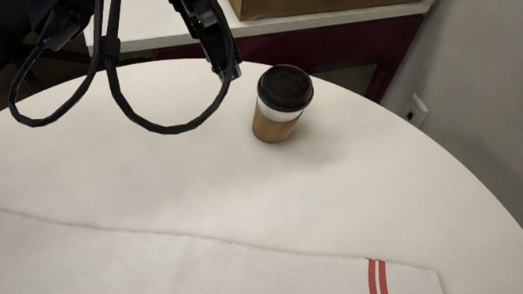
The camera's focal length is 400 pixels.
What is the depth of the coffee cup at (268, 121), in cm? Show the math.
Actual span ~ 6.3 cm
Endpoints: (253, 116), (293, 129)
Span in the image = sqrt((293 - 253)**2 + (129 - 116)**2) = 42 px
Depth = focal length * actual span / span in the image = 400 * 6.3 / 42 = 60.0 cm
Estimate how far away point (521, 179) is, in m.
0.82
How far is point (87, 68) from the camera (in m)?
1.67
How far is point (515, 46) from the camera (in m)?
0.78
